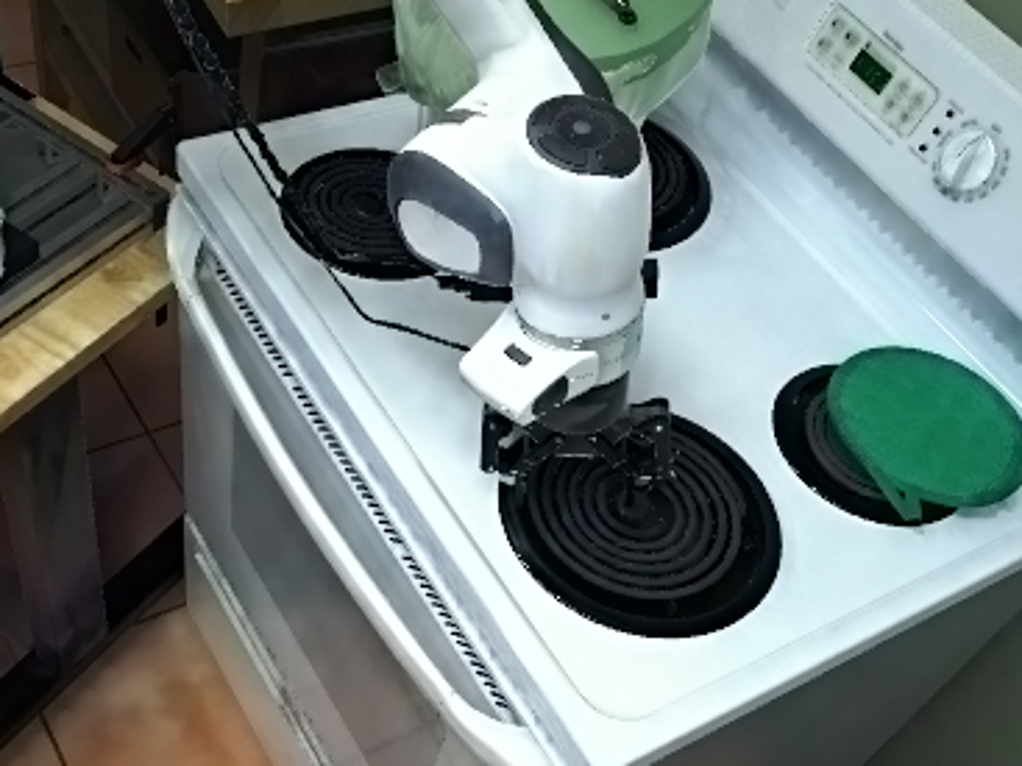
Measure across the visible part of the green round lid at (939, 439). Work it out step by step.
Physical size: about 19.1 cm
Edge pixels: (866, 350), (992, 503)
Apparent size = sqrt((992 - 866)^2 + (503 - 350)^2) = 198 px
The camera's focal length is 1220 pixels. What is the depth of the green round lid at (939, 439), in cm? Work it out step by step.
Distance from the camera = focal length * physical size / apparent size = 1220 * 19.1 / 198 = 117.7 cm
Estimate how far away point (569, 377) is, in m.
0.812
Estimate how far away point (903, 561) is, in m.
1.054
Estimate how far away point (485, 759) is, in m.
0.965
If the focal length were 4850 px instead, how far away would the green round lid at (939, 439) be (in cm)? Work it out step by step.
Distance from the camera = focal length * physical size / apparent size = 4850 * 19.1 / 198 = 467.9 cm
